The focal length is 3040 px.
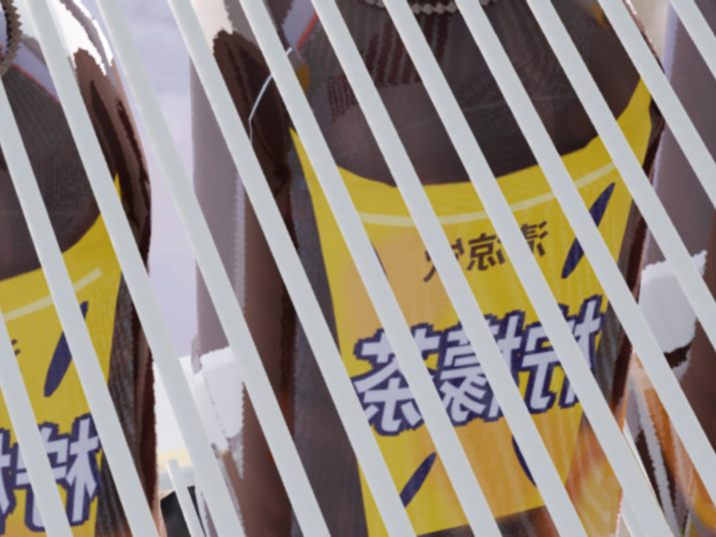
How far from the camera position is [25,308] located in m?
0.52

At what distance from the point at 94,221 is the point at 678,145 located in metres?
0.15

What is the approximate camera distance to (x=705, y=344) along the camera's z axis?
62.6 cm

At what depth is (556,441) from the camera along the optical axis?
23.51 inches

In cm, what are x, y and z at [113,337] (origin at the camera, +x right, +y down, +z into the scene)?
(-4.3, 1.2, 53.9)

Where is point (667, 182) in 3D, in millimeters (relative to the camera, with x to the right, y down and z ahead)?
(64, -18, 633)

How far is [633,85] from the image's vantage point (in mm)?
544

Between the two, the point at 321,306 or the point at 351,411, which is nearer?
the point at 351,411

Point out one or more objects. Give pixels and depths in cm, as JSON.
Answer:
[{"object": "white fridge shelf", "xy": [600, 267], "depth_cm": 37.9}]

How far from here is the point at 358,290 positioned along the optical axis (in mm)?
550

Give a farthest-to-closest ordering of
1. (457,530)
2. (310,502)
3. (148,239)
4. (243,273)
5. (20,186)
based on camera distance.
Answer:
(457,530) → (243,273) → (148,239) → (20,186) → (310,502)

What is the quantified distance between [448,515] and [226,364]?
5.3 centimetres

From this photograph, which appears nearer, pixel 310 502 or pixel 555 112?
pixel 310 502

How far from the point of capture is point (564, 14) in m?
0.54

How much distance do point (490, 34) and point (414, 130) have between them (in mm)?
122

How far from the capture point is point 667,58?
62.1cm

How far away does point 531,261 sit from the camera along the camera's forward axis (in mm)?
379

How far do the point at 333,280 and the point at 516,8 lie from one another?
0.193 feet
